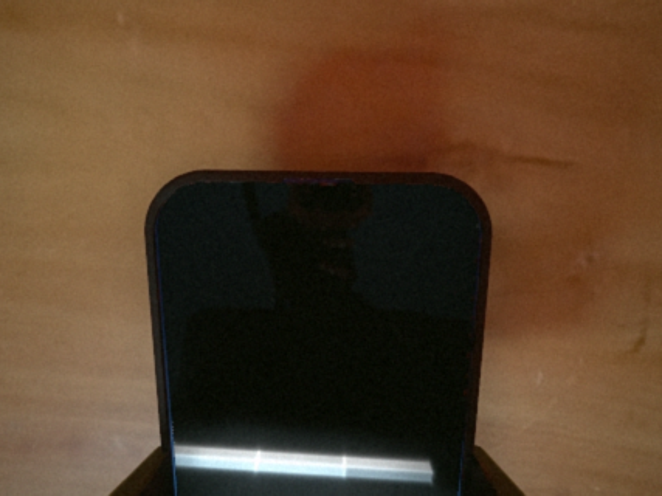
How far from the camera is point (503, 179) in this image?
0.378 feet

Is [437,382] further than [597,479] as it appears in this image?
No

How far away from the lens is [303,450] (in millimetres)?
89

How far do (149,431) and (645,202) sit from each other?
0.18 metres

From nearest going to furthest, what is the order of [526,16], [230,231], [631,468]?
[230,231], [526,16], [631,468]

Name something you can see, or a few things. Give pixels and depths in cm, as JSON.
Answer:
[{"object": "black rounded slab", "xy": [487, 239], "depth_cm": 7.8}]

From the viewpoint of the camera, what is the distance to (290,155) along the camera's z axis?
0.380 feet

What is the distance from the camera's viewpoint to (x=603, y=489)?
0.429 ft

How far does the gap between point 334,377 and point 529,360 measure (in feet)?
0.25

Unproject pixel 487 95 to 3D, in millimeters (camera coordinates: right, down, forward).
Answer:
(47, -46, 112)

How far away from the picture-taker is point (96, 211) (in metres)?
0.12

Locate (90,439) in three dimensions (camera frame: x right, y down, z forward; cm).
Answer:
(-8.5, 6.8, 13.2)

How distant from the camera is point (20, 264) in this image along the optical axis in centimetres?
12.3

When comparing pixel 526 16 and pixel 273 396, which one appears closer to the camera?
pixel 273 396

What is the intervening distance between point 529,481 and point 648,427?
0.146 feet

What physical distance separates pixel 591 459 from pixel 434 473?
0.08m

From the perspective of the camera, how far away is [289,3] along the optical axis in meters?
0.11

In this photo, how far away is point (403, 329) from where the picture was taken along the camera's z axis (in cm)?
8.3
